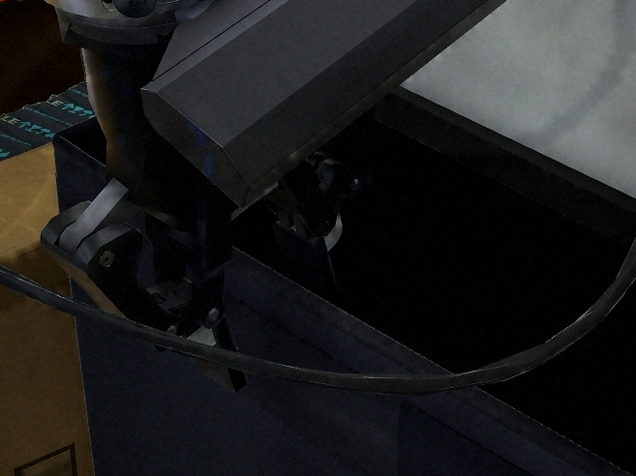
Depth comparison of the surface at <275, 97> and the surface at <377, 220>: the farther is the surface at <377, 220>.
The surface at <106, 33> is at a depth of 21.8 inches.
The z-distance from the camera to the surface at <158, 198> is 23.7 inches.
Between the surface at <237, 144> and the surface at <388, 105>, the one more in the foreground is the surface at <237, 144>.
